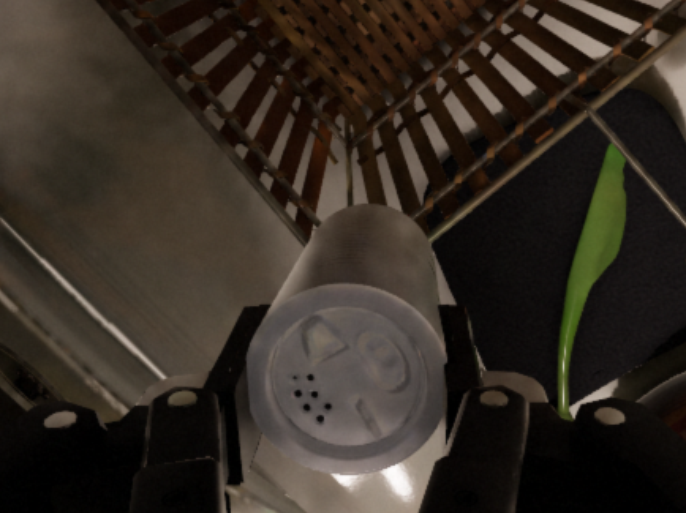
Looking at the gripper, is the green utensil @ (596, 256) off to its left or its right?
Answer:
right
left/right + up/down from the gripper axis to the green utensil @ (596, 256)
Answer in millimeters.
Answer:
109 millimetres to the right, 54 millimetres down
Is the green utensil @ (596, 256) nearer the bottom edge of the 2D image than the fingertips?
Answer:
no
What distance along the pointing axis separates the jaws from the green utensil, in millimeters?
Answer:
184 millimetres
